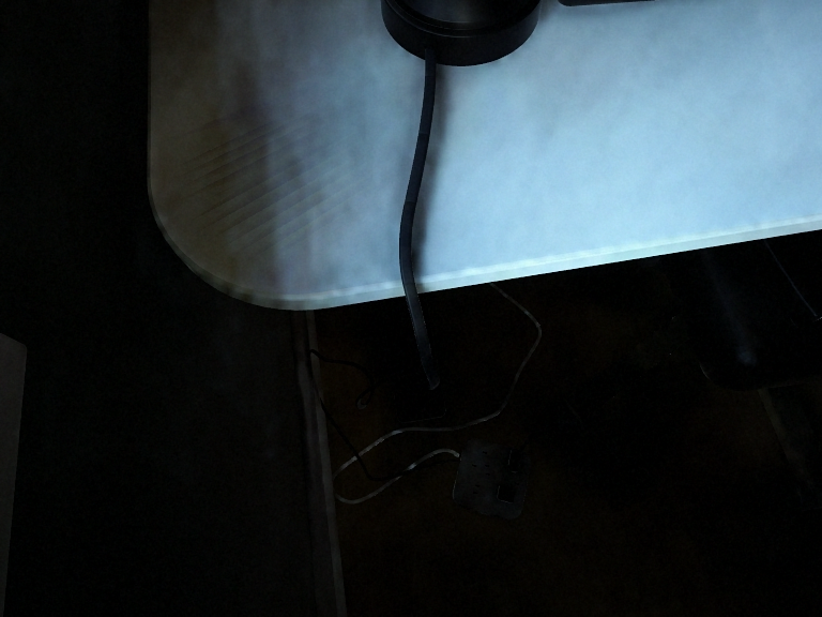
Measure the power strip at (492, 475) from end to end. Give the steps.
Real span ≈ 10.6 cm
Edge pixels: (483, 514), (501, 444)
Span in pixels = sqrt((501 - 483)^2 + (514 - 444)^2) = 72 px
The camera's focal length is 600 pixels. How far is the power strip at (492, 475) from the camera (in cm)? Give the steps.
Distance from the camera = focal length * real span / span in pixels = 600 * 10.6 / 72 = 88.3 cm
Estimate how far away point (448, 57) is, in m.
0.31
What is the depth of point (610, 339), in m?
1.03
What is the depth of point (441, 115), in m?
0.30
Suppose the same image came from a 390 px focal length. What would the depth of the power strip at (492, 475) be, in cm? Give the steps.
Distance from the camera = focal length * real span / span in pixels = 390 * 10.6 / 72 = 57.4 cm
